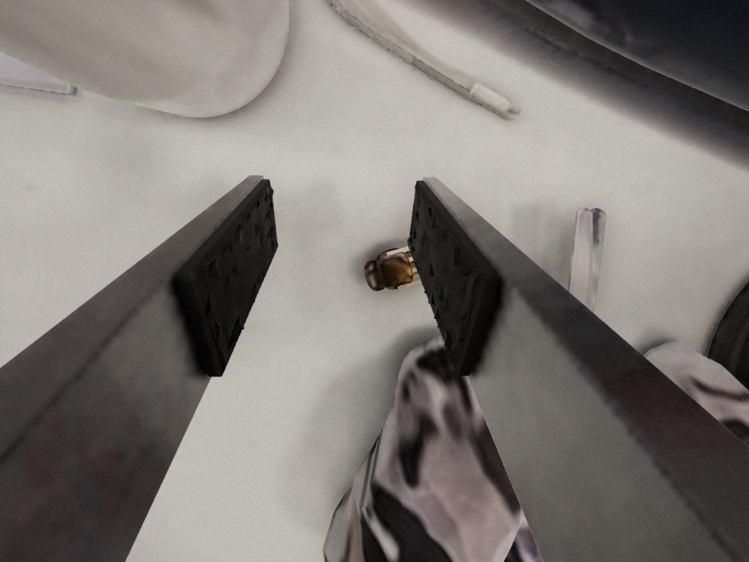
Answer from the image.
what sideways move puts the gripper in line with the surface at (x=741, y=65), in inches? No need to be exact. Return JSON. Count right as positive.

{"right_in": 5}

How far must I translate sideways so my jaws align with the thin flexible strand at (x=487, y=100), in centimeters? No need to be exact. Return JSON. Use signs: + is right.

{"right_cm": 6}

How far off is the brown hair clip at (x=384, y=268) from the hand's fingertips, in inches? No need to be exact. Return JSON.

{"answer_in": 2}

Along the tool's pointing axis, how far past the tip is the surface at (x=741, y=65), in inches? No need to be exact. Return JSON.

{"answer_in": 1}

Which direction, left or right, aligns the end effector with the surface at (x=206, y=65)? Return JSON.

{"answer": "left"}

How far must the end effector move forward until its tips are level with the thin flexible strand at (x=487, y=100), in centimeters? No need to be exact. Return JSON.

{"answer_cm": 6}

